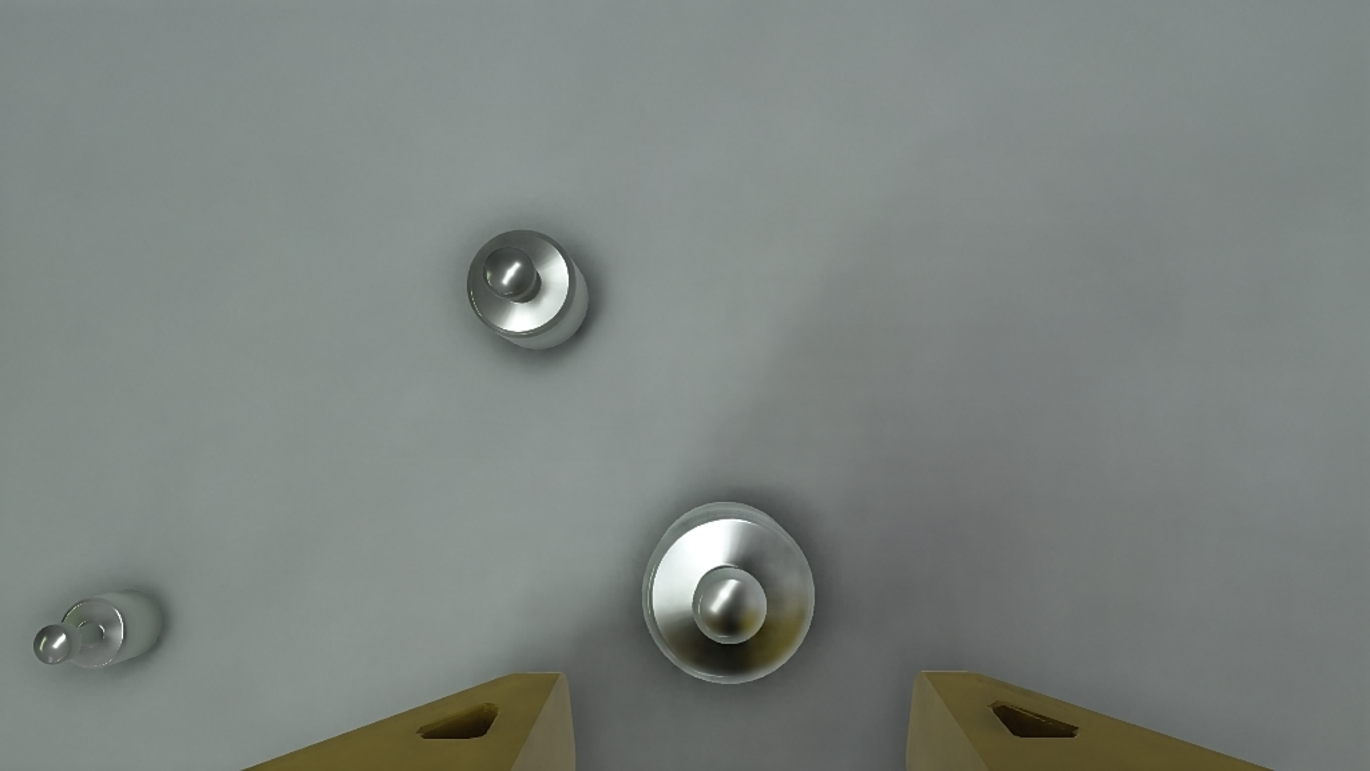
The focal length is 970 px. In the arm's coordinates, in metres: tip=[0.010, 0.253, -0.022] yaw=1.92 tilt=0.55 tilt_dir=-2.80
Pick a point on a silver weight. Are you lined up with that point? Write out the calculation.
Silver weight: pixel (752, 603)
Spot straight below the gripper: (735, 679)
Offset right in the picture ≈ 0.001 m
Offset up in the picture ≈ 0.009 m
Picture right, in the arm's axes = (cos(yaw), sin(yaw)) = (cos(1.92), sin(1.92)) = (-0.342, 0.940)
Picture up, in the arm's axes = (-sin(yaw), cos(yaw)) = (-0.940, -0.342)
Move = offset right · picture right + offset up · picture up = 0.001 · (-0.342, 0.940) + 0.009 · (-0.940, -0.342) = (-0.009, -0.002) m
Goal = tip + move = (0.010, 0.253) + (-0.009, -0.002) = (0.001, 0.251) m
Distance to move = √((-0.009)² + (-0.002)²) = 0.009 m
Lined up (within 0.02 m)? 0.009 < 0.02, so yes
